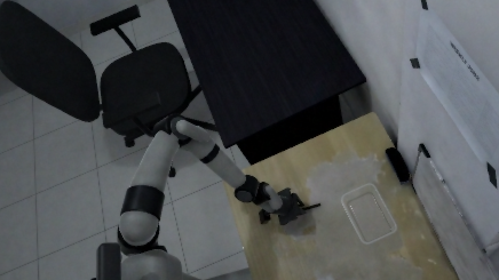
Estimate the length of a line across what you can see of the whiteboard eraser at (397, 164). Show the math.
Physical size ≈ 12.7 cm
Edge pixels: (389, 147), (407, 182)
Apparent size = √((407 - 389)² + (182 - 147)²) = 39 px
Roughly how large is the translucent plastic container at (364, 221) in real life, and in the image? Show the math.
Physical size ≈ 17.1 cm
Edge pixels: (356, 188), (381, 238)
Apparent size = √((381 - 356)² + (238 - 188)²) = 56 px
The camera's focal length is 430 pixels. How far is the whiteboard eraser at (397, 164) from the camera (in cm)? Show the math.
Depth = focal length · physical size / apparent size = 430 · 12.7 / 39 = 140.0 cm
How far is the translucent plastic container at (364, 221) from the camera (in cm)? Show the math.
Depth = focal length · physical size / apparent size = 430 · 17.1 / 56 = 131.3 cm
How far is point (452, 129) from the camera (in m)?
0.904
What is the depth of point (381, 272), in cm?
129.3
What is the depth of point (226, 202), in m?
2.304
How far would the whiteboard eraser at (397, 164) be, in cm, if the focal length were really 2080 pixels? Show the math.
Depth = focal length · physical size / apparent size = 2080 · 12.7 / 39 = 677.3 cm
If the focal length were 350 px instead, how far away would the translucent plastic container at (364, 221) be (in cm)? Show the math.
Depth = focal length · physical size / apparent size = 350 · 17.1 / 56 = 106.9 cm
